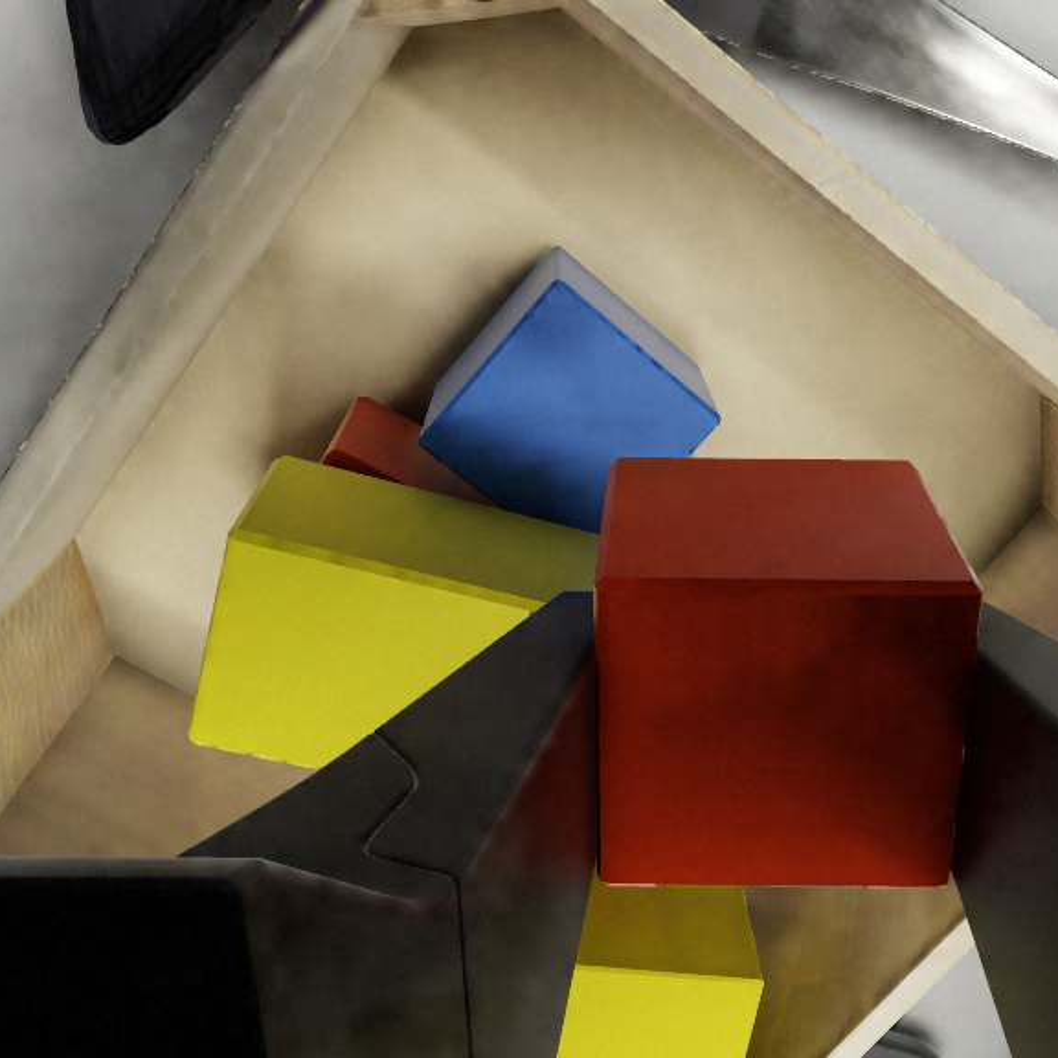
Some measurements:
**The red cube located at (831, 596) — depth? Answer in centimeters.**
The red cube located at (831, 596) sits about 9.0 cm away.

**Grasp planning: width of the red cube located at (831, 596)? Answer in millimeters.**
I'd say 28 mm.

